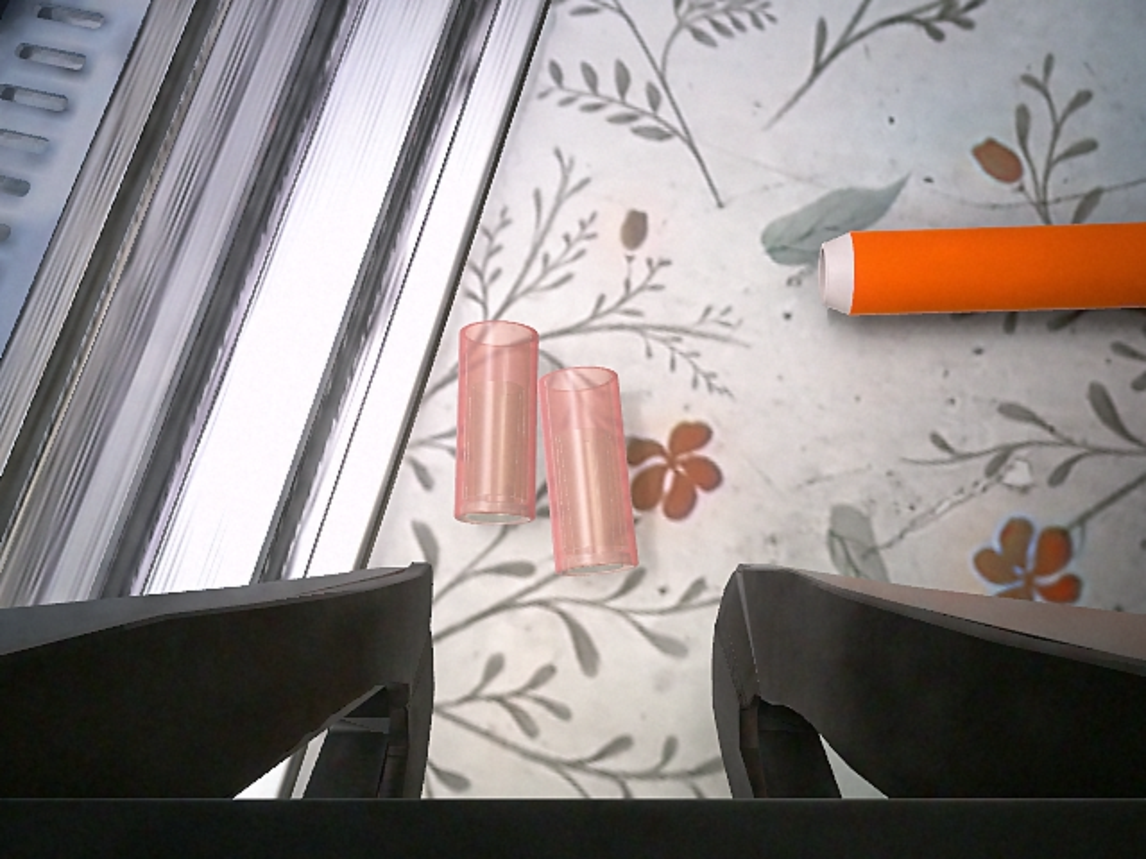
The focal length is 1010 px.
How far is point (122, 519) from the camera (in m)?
0.199
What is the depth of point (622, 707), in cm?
17.8
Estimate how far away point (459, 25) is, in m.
0.226
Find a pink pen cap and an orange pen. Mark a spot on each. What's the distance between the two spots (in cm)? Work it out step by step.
Pink pen cap: pixel (573, 491), depth ≈ 17.3 cm
Orange pen: pixel (1077, 265), depth ≈ 17.1 cm
Gap across the image ≈ 9.4 cm
Depth gap = 17.3 - 17.1 = 0.2 cm
Distance = √(gap across the image² + depth gap²) = √(9.4² + 0.2²) = 9.4 cm
